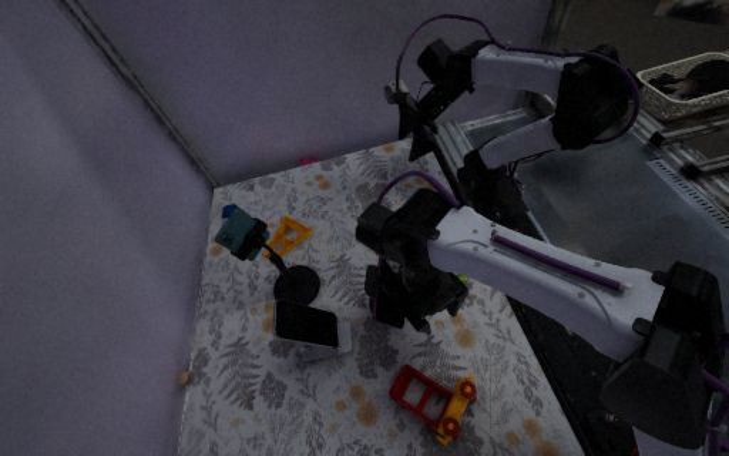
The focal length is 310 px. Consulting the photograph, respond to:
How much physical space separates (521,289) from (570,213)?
1.982 ft

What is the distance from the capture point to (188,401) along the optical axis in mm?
652

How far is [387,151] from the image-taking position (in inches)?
39.04

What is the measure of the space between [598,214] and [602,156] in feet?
0.675

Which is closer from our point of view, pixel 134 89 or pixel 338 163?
pixel 134 89

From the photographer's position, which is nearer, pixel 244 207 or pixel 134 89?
pixel 134 89

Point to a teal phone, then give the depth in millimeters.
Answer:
(231, 235), 555 millimeters

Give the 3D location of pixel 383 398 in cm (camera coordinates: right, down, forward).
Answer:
(3.7, 32.4, 59.9)

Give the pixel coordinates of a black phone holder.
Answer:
[306, 282]

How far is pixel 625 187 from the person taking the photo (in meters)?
0.778

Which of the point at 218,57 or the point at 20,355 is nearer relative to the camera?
the point at 20,355

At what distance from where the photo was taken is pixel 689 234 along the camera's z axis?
2.251ft

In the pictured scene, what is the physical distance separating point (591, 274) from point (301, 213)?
2.467 feet

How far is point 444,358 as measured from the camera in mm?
622

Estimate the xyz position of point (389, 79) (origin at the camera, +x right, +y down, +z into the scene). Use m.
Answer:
(0.069, -0.412, 0.870)

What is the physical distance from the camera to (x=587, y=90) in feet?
1.467

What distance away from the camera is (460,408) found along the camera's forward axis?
53.0cm

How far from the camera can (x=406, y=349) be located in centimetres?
64.2

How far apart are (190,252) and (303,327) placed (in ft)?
1.471
